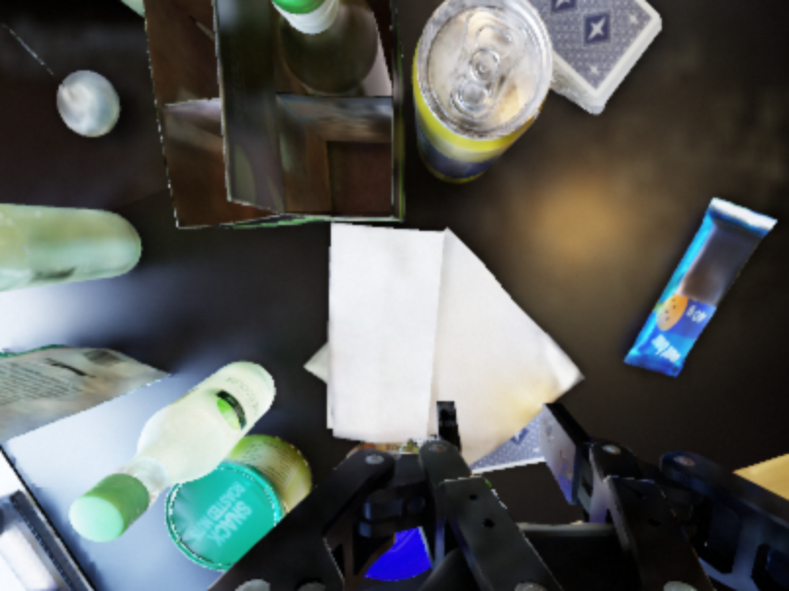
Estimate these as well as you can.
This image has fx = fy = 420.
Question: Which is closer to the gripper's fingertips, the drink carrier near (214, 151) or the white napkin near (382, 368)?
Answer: The white napkin

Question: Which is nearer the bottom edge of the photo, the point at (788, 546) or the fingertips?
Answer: The point at (788, 546)

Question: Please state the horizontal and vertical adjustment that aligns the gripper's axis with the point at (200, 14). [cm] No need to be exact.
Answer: 15 cm to the left, then 19 cm up

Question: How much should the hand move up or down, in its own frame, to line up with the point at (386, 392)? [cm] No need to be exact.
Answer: 5 cm down

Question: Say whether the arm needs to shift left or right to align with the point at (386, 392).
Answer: Left

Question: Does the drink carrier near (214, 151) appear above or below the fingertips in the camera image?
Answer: Above

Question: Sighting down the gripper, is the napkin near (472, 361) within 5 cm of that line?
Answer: Yes

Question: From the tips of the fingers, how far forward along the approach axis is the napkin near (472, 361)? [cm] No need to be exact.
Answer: Roughly 17 cm

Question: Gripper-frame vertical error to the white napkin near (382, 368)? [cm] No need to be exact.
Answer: 3 cm down

